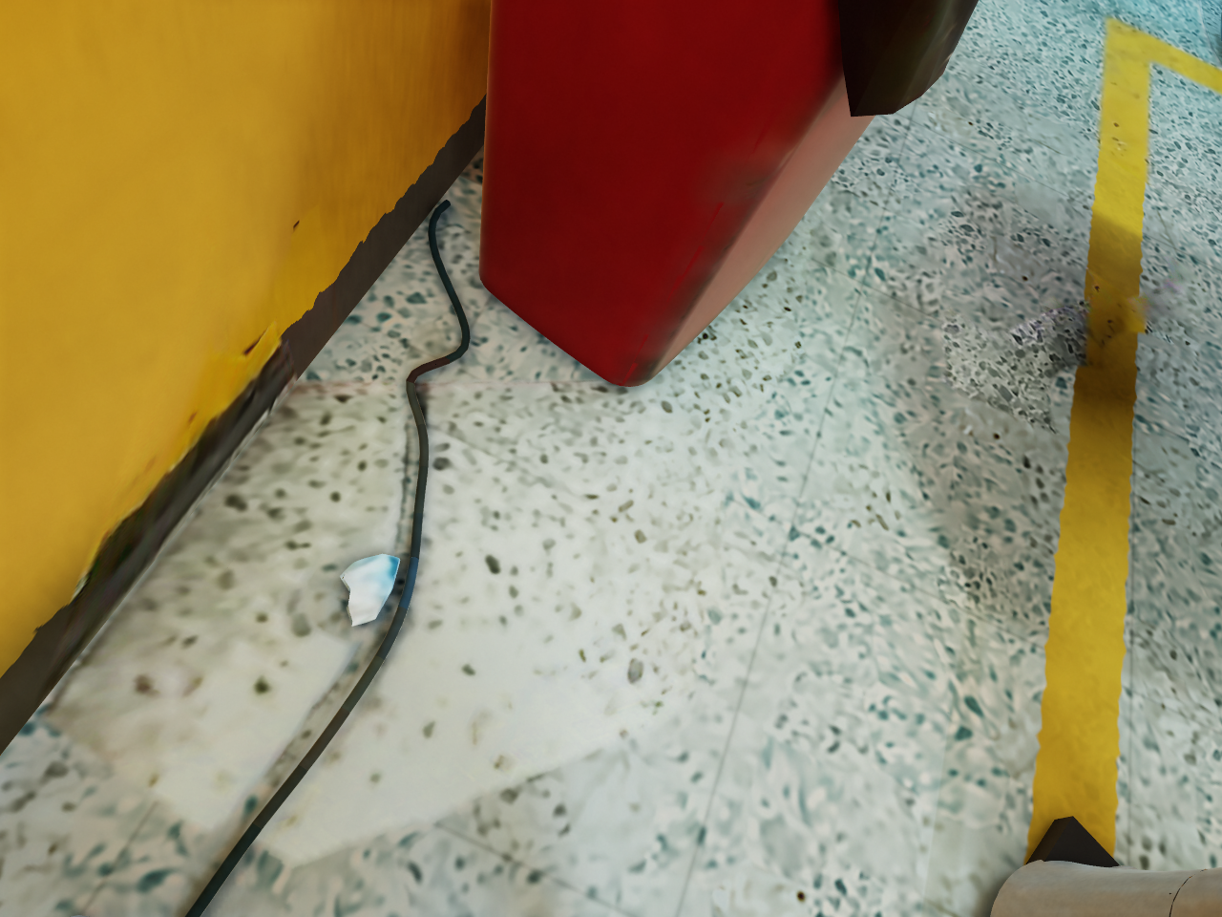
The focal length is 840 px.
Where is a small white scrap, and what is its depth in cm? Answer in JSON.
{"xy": [363, 581], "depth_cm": 60.1}
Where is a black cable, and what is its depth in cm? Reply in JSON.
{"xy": [243, 840], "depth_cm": 49.6}
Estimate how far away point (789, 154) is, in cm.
52.4
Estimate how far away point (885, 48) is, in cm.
42.5
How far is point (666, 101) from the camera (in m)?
0.52
